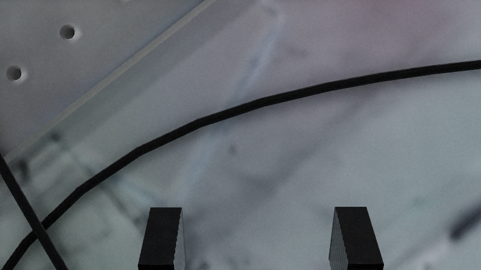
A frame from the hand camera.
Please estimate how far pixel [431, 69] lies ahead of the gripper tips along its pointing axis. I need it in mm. ~86 mm
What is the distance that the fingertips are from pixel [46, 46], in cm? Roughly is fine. ~12 cm
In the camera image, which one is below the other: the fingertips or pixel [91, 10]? The fingertips
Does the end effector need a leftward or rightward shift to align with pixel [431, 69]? Right
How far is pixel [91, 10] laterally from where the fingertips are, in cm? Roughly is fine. Left 6 cm
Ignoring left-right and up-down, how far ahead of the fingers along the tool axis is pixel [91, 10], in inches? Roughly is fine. ~4 in
